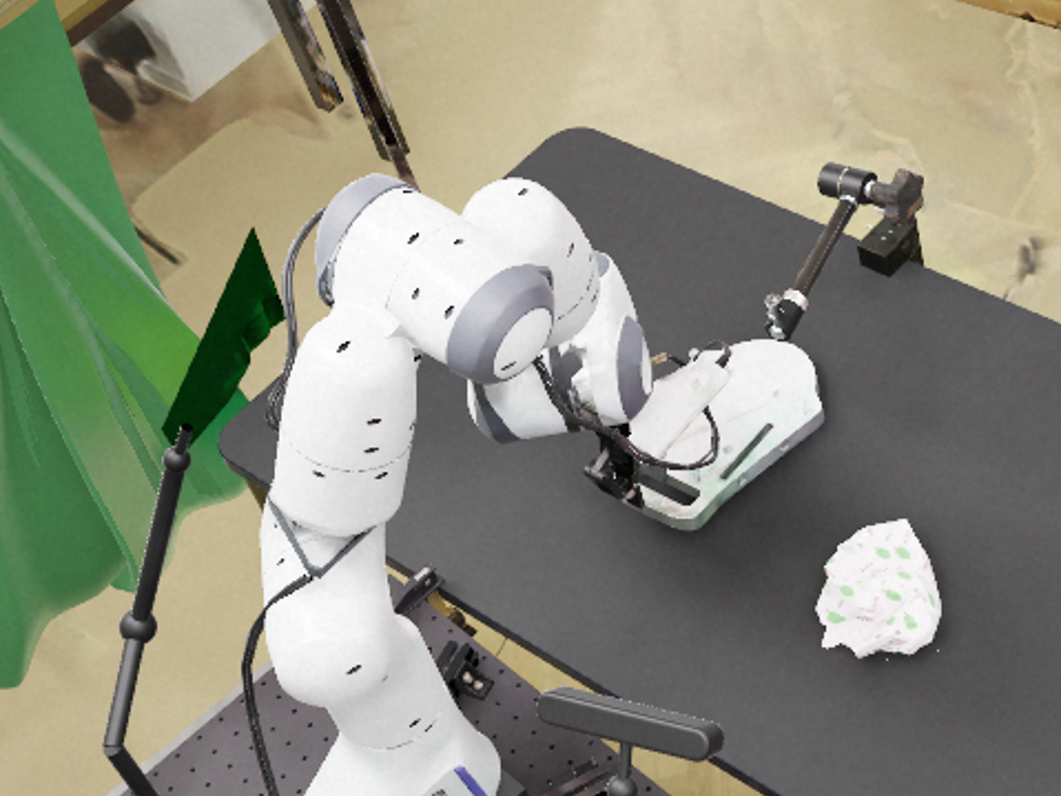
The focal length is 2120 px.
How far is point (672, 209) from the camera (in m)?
2.768
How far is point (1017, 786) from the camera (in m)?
2.099
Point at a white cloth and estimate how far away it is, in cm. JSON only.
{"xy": [856, 610], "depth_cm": 225.6}
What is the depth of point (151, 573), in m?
2.194
